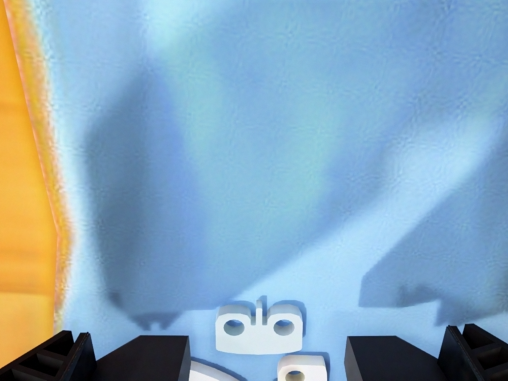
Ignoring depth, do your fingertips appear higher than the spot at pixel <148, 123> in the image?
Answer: no
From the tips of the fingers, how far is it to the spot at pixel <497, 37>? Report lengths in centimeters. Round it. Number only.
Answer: 7
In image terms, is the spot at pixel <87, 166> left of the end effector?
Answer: yes
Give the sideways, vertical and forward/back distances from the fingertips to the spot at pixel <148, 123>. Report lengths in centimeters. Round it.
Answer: 2 to the left; 4 up; 1 forward
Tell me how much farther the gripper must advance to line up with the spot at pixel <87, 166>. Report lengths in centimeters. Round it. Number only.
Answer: 1
